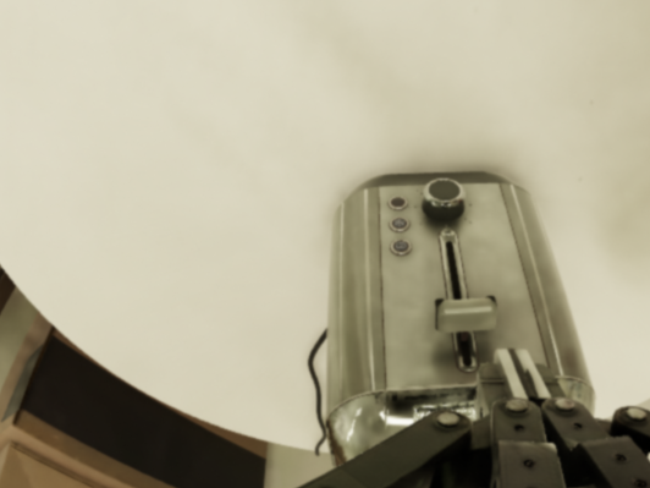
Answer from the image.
- Work out how far the spot at 59,369 is from the camera's viewpoint.
- 0.785 meters.
- how far away is the spot at 49,423 from the camera in this shot
- 0.720 meters.
- Judge whether the spot at 38,261 lies more than 0.29 meters away from the camera.
- Yep.
- So which is further, the spot at 218,255 or the spot at 419,245?
- The spot at 218,255.
- From the camera's point of view, is the spot at 456,175 or the spot at 67,268 farther away?
- The spot at 67,268.
